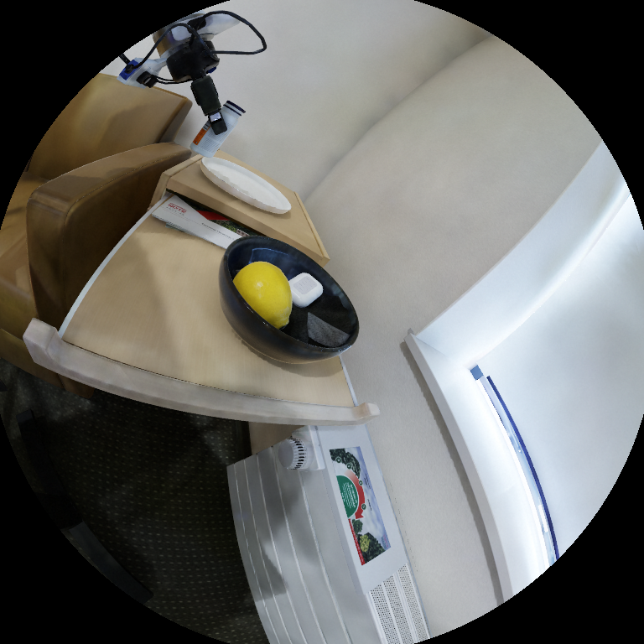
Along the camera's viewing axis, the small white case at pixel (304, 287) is 0.314 m out.
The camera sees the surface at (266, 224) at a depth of 0.407 m.
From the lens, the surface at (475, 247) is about 0.347 m away.
